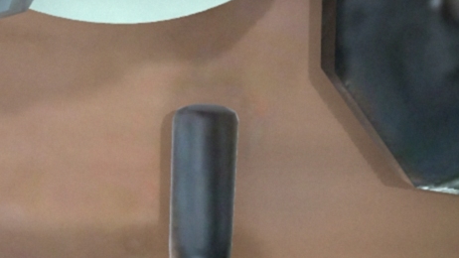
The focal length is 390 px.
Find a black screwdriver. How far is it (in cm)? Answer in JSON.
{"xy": [208, 158], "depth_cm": 10.0}
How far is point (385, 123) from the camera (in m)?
0.10
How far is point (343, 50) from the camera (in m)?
0.10
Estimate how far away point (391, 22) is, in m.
0.10
